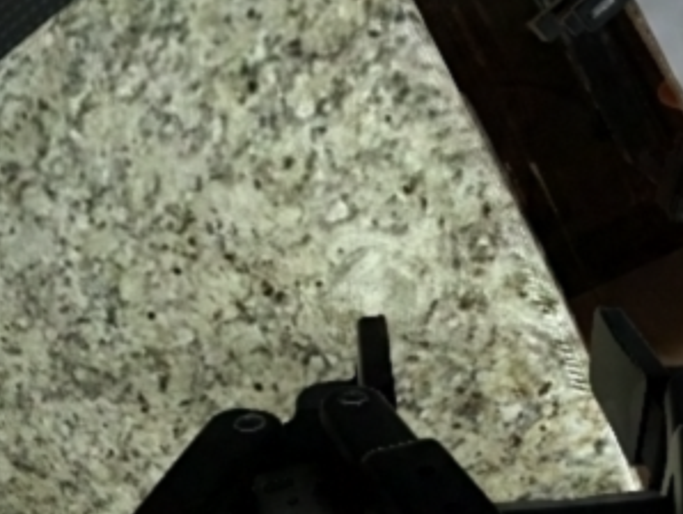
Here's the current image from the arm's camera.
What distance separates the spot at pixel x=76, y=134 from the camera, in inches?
14.8 in
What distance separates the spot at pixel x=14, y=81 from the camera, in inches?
14.6 in
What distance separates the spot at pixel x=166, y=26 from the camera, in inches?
13.8 in
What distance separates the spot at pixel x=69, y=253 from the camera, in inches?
15.6 in
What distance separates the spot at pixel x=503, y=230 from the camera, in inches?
14.2 in
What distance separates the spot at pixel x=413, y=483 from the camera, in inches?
3.6 in
